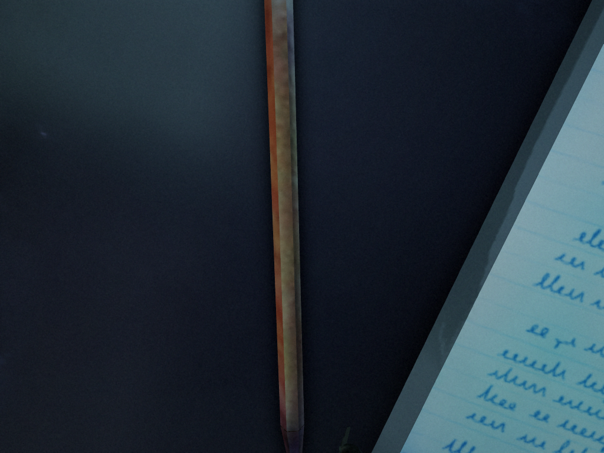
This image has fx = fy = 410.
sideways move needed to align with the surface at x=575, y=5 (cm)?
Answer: 8.8 cm right
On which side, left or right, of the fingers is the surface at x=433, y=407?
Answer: right
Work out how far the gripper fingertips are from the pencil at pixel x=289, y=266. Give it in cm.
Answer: 5.4 cm
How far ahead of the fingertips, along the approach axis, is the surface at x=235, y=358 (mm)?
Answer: 46 mm
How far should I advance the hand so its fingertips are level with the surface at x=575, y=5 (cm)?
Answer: 7.6 cm
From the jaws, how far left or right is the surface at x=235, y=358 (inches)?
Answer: 0.7 in left
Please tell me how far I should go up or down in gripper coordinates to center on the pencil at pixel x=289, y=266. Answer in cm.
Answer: 2.6 cm up
